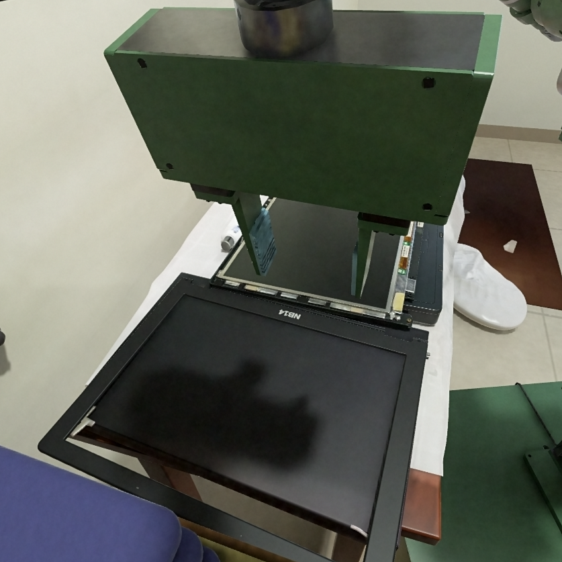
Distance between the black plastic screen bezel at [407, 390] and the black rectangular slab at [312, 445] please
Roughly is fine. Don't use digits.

Eleven centimetres

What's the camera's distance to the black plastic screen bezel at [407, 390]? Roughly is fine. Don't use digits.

Forty-one centimetres

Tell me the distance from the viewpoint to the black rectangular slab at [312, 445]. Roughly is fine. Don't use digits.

Thirty-eight centimetres

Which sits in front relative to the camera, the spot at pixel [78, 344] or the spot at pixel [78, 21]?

The spot at pixel [78, 21]

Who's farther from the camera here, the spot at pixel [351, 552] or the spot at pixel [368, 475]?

The spot at pixel [351, 552]

